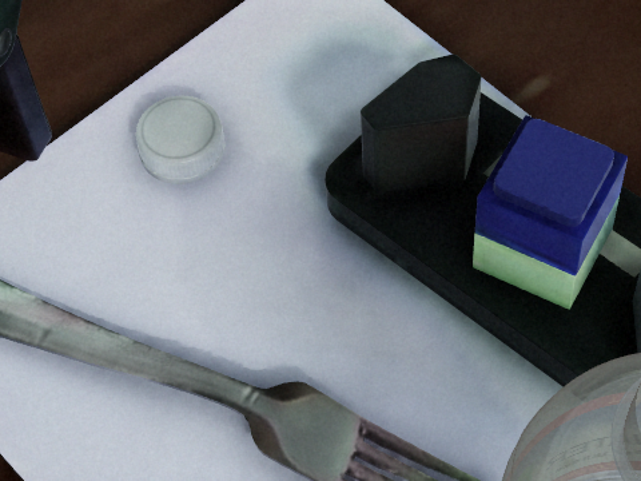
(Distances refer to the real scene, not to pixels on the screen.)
- Checking: how far is the spot at (x=399, y=116) from the spot at (x=8, y=233)? Use a full sentence.
- The 3D distance between the spot at (x=399, y=116) and the spot at (x=8, y=233) comes to 13.5 cm.
- How far do you reckon the spot at (x=278, y=317) is from the silver fork at (x=314, y=445)? Use a full sentence.
- The Euclidean distance from the spot at (x=278, y=317) to the silver fork at (x=314, y=445) measures 4.7 cm.
- Estimate the camera's range to the spot at (x=8, y=233). Use a full sentence.
- In camera coordinates, the spot at (x=8, y=233) has a depth of 49.4 cm.
- Between the spot at (x=358, y=31) and the spot at (x=566, y=206), which is at greater depth? Use a full sentence.
- Ranking the spot at (x=358, y=31) and the spot at (x=566, y=206) by depth, the farther comes out as the spot at (x=358, y=31).
- What depth would a depth sensor at the camera report for the silver fork at (x=314, y=445)? Use a full sentence.
- The camera sees the silver fork at (x=314, y=445) at a depth of 44.5 cm.
- What depth does the camera see the spot at (x=278, y=317) at? Use a full sentence.
- The camera is separated from the spot at (x=278, y=317) by 47.3 cm.
- Give the depth of the spot at (x=399, y=116) relative to the camera. Use a full sentence.
- The spot at (x=399, y=116) lies at roughly 45.1 cm from the camera.
- Less than 23 cm between the lens and the spot at (x=509, y=406)? Write 1 for yes and 0 for no.
- 0
